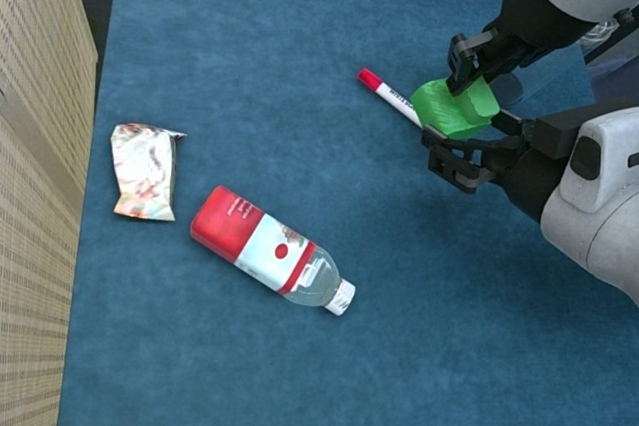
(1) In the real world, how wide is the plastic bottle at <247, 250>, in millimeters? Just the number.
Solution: 66
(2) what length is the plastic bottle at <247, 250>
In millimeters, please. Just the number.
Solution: 171
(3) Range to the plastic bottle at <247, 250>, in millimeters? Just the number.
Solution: 516
